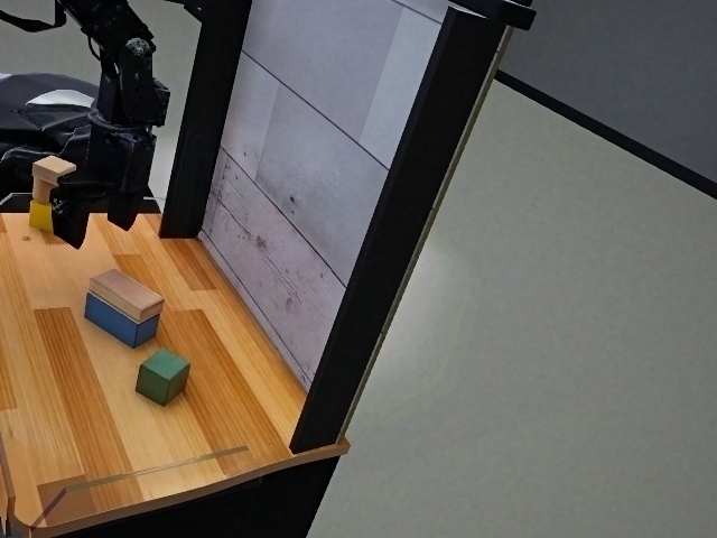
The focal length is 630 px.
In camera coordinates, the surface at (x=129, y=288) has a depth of 0.55 meters.
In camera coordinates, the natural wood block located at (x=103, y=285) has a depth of 0.55 meters.
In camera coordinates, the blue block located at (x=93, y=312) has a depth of 0.56 meters.
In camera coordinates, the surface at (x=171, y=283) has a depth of 0.66 meters.
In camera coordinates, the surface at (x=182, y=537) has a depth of 0.49 meters.
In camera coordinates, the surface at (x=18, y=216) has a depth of 0.67 meters.
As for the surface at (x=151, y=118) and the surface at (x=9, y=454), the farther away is the surface at (x=151, y=118).
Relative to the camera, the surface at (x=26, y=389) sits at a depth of 0.48 meters.
